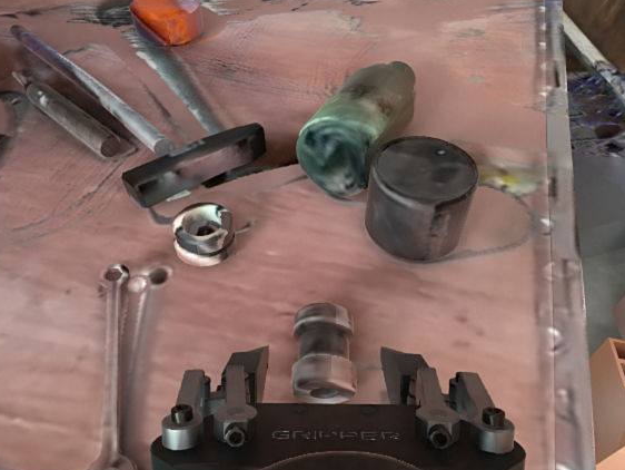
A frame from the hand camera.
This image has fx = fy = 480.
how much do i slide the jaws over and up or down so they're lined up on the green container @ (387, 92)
Just 5cm to the right and 15cm up.
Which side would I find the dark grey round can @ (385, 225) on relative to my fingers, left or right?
Looks like right.
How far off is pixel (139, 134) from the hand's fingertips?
Looks like 24cm.
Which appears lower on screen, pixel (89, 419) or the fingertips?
In the image, pixel (89, 419) appears lower than the fingertips.
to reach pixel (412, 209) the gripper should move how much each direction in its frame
5cm to the right, 7cm up and 5cm forward, gripper frame.
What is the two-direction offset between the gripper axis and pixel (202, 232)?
The sideways and vertical offset from the gripper's axis to pixel (202, 232) is 8cm to the left and 5cm up.
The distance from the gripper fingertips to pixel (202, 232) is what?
Estimated at 13cm.
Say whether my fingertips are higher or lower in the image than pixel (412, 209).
In the image, the fingertips appear lower than pixel (412, 209).
